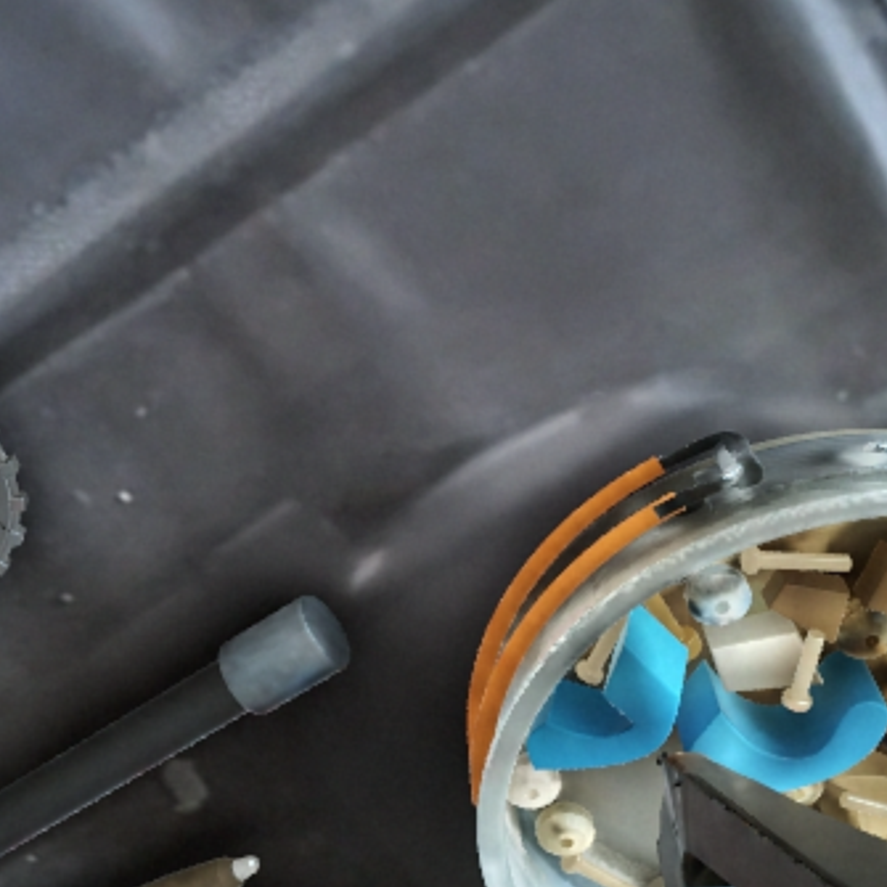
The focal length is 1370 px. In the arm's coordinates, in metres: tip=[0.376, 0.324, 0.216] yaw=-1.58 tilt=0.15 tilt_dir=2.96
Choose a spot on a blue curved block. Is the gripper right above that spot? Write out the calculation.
Blue curved block: pixel (599, 718)
Where the gripper would land: (328, 381)
Offset right in the image ~ 0.058 m
Offset up in the image ~ -0.068 m
Image right, in the arm's axes = (cos(yaw), sin(yaw)) = (cos(-1.58), sin(-1.58)) = (-0.009, -1.000)
Image up, in the arm's axes = (-sin(yaw), cos(yaw)) = (1.000, -0.009)
Move = offset right * image right + offset up * image up = 0.058 * (-0.009, -1.000) + (-0.068) * (1.000, -0.009) = (-0.069, -0.057) m
New position = tip + move = (0.376, 0.324) + (-0.069, -0.057) = (0.307, 0.267) m
Length of the move = sqrt((-0.069)**2 + (-0.057)**2) = 0.089 m
Lined up (within 0.02 m)? 0.089 >= 0.02, so no
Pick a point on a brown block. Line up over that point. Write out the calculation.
Brown block: pixel (811, 594)
Where the gripper would land: (328, 381)
Offset right in the image ~ 0.098 m
Offset up in the image ~ -0.041 m
Image right, in the arm's axes = (cos(yaw), sin(yaw)) = (cos(-1.58), sin(-1.58)) = (-0.009, -1.000)
Image up, in the arm's axes = (-sin(yaw), cos(yaw)) = (1.000, -0.009)
Move = offset right * image right + offset up * image up = 0.098 * (-0.009, -1.000) + (-0.041) * (1.000, -0.009) = (-0.042, -0.098) m
New position = tip + move = (0.376, 0.324) + (-0.042, -0.098) = (0.334, 0.226) m
Length of the move = sqrt((-0.042)**2 + (-0.098)**2) = 0.107 m
Already lined up (within 0.02 m)? 0.107 >= 0.02, so no
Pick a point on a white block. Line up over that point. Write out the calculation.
White block: pixel (771, 639)
Where the gripper would land: (328, 381)
Offset right in the image ~ 0.091 m
Offset up in the image ~ -0.051 m
Image right, in the arm's axes = (cos(yaw), sin(yaw)) = (cos(-1.58), sin(-1.58)) = (-0.009, -1.000)
Image up, in the arm's axes = (-sin(yaw), cos(yaw)) = (1.000, -0.009)
Move = offset right * image right + offset up * image up = 0.091 * (-0.009, -1.000) + (-0.051) * (1.000, -0.009) = (-0.052, -0.091) m
New position = tip + move = (0.376, 0.324) + (-0.052, -0.091) = (0.324, 0.233) m
Length of the move = sqrt((-0.052)**2 + (-0.091)**2) = 0.105 m
Already lined up (within 0.02 m)? 0.105 >= 0.02, so no
